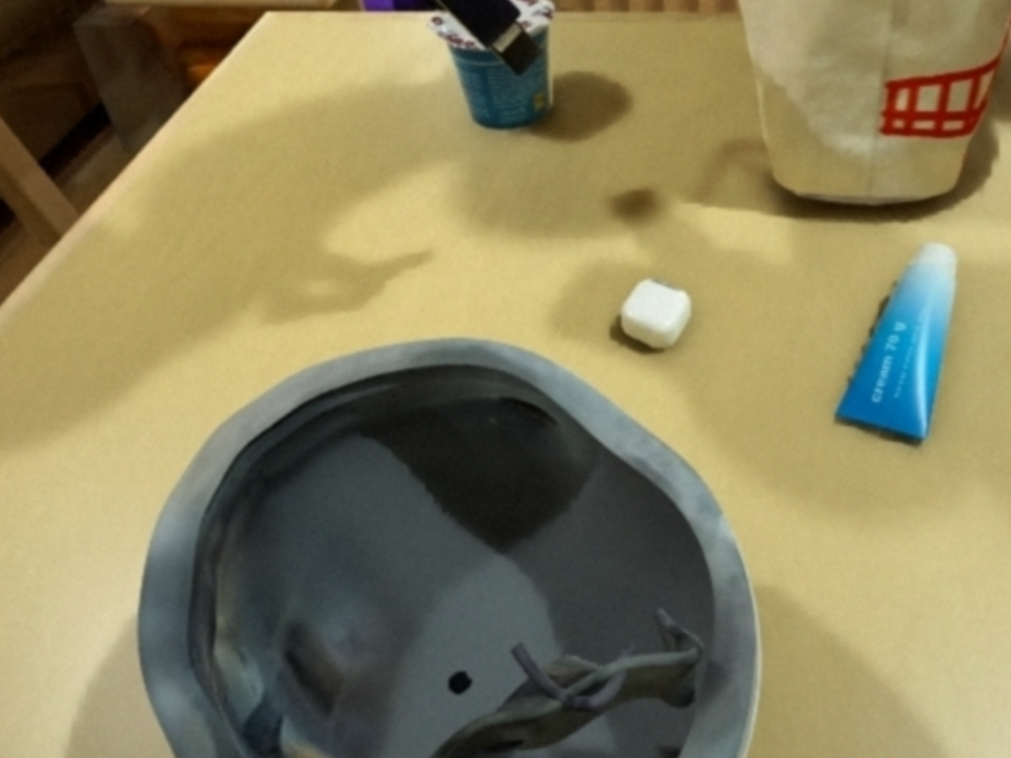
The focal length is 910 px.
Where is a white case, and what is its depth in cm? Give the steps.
Location: (651, 319)
Endpoints: (627, 300), (684, 326)
Span in the image = sqrt((684 - 627)^2 + (326 - 300)^2) = 63 px
Real span ≈ 3.9 cm
Distance from the camera = focal length * real span / span in the image = 910 * 3.9 / 63 = 56.3 cm
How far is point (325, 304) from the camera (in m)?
0.630
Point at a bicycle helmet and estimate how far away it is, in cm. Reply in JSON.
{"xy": [421, 676], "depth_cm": 40.5}
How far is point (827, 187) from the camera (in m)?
0.624
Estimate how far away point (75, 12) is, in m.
2.101
